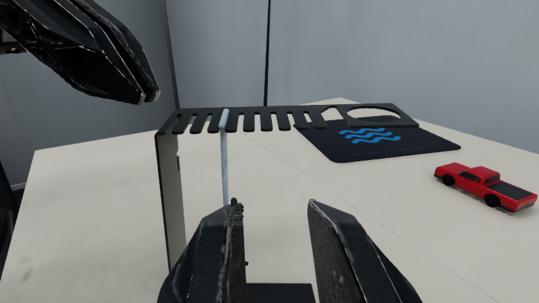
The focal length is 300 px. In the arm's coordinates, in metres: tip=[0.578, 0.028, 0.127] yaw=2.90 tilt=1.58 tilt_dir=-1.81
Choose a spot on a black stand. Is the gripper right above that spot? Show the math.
Black stand: at (169, 208)
Where the gripper would land: below the picture
Offset right in the picture ~ -0.060 m
Offset up in the picture ~ 0.074 m
Picture right, in the arm's axes = (cos(yaw), sin(yaw)) = (cos(2.90), sin(2.90)) = (-0.971, 0.239)
Picture up, in the arm's axes = (-sin(yaw), cos(yaw)) = (-0.239, -0.971)
Move = offset right * picture right + offset up * picture up = -0.060 * (-0.971, 0.239) + 0.074 * (-0.239, -0.971) = (0.041, -0.086) m
New position = tip + move = (0.578, 0.028) + (0.041, -0.086) = (0.619, -0.058) m
Length of the move = sqrt(0.041**2 + (-0.086)**2) = 0.095 m
Lined up (within 0.02 m)? 0.095 >= 0.02, so no
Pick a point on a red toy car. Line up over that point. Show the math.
Red toy car: at (491, 190)
Where the gripper would land: below the picture
Offset right in the picture ~ 0.302 m
Offset up in the picture ~ 0.247 m
Picture right, in the arm's axes = (cos(yaw), sin(yaw)) = (cos(2.90), sin(2.90)) = (-0.971, 0.239)
Picture up, in the arm's axes = (-sin(yaw), cos(yaw)) = (-0.239, -0.971)
Move = offset right * picture right + offset up * picture up = 0.302 * (-0.971, 0.239) + 0.247 * (-0.239, -0.971) = (-0.352, -0.168) m
New position = tip + move = (0.578, 0.028) + (-0.352, -0.168) = (0.226, -0.140) m
Length of the move = sqrt((-0.352)**2 + (-0.168)**2) = 0.390 m
Lined up before the move (within 0.02 m)? 0.390 >= 0.02, so no
